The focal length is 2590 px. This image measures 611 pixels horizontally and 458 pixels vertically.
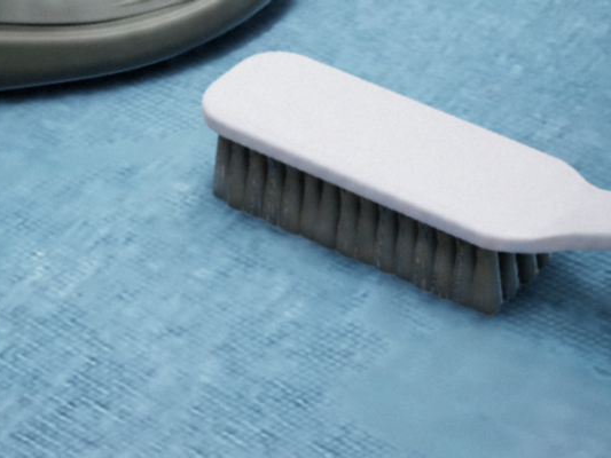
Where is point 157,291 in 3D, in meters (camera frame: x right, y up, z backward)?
(-0.037, -0.016, -0.652)

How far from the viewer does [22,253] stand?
665 millimetres

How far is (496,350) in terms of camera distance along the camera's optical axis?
632mm

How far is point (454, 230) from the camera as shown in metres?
0.627

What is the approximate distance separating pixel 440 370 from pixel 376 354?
17 millimetres

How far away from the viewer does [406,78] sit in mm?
731

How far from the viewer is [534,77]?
73.0cm

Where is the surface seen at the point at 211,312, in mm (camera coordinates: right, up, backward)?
(-23, -21, -645)

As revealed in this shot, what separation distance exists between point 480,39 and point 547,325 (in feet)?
0.438

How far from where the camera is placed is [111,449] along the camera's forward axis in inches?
23.76

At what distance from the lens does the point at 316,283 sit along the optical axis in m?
0.654

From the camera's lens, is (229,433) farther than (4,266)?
No

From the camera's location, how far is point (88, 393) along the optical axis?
62.0 cm

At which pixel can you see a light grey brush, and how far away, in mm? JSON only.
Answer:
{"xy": [284, 151], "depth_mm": 650}

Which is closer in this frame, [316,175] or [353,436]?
[353,436]

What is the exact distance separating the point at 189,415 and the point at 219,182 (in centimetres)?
8.7

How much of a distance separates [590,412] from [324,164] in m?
0.092
